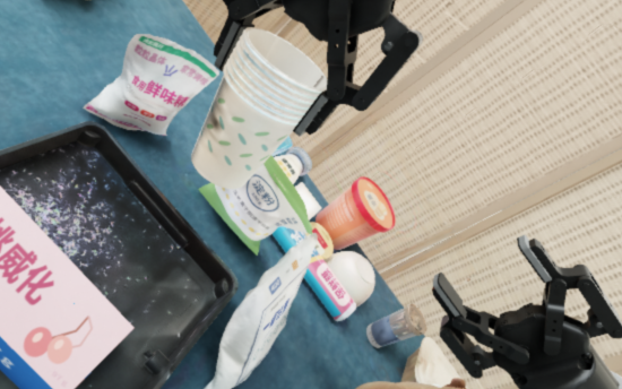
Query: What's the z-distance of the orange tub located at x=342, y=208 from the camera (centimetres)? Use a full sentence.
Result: The image puts the orange tub located at x=342, y=208 at a depth of 76.6 cm.
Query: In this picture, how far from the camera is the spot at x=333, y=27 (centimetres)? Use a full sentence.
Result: Measured from the camera, the spot at x=333, y=27 is 25.8 cm away.
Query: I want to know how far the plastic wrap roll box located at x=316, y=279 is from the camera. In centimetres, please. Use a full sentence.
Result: The plastic wrap roll box located at x=316, y=279 sits 67.5 cm from the camera.
